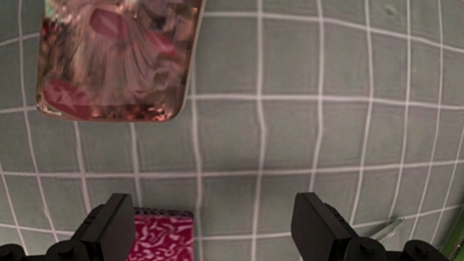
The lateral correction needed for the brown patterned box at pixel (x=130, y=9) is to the left.
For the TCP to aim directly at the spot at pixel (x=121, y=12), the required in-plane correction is 4.1 cm left and 8.6 cm up.
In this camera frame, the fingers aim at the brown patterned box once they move up.
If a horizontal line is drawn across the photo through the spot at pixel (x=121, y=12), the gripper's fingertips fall below it.
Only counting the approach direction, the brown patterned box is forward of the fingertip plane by 2.2 cm.
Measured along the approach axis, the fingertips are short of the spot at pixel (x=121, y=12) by 2.2 cm.
